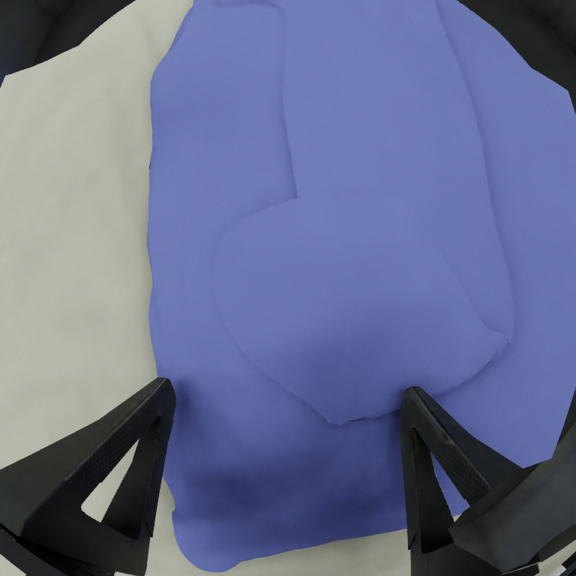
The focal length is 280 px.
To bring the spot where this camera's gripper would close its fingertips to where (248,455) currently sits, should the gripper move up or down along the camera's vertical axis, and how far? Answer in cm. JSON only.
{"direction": "down", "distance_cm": 3.0}

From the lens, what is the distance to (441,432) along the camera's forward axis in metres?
0.066

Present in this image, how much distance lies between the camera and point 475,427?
0.110m

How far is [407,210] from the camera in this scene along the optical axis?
0.349ft

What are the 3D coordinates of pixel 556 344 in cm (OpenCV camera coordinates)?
(16.1, 3.4, 11.4)

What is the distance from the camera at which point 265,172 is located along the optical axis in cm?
10.9

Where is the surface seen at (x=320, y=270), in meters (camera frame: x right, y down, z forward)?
(0.012, -0.007, 0.105)

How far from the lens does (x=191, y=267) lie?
108 millimetres

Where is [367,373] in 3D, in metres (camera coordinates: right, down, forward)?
(0.031, 0.033, 0.105)

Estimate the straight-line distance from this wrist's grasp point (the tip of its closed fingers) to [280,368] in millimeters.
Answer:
12

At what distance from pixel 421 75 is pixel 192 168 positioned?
5.00 inches

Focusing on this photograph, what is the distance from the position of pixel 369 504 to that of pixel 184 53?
0.251 m

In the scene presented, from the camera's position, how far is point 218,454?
10.5cm

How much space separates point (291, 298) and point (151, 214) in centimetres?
7.3

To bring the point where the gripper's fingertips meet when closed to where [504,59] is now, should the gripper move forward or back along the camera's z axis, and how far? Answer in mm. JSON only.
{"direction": "forward", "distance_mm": 20}

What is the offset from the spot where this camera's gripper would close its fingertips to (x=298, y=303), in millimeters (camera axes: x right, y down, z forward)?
(4, -34, 6)

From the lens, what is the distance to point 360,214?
106 millimetres

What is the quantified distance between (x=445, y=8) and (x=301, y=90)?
16.2cm

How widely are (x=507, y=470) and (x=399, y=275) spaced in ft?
0.259

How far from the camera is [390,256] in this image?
0.106 m

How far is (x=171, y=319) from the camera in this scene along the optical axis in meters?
0.108
